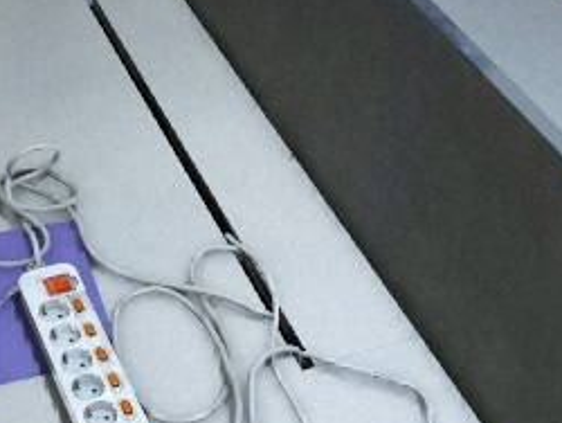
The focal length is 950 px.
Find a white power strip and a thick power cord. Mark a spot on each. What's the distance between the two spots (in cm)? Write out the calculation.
White power strip: at (43, 289), depth ≈ 119.6 cm
Thick power cord: at (228, 349), depth ≈ 121.1 cm
Offset across the image ≈ 24.3 cm
Depth offset = 121.1 - 119.6 = 1.5 cm
Total distance = √(offset across the image² + depth offset²) = √(24.3² + 1.5²) = 24.3 cm
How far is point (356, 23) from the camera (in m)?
1.24
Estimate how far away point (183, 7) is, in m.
1.77
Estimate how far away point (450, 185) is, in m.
1.13
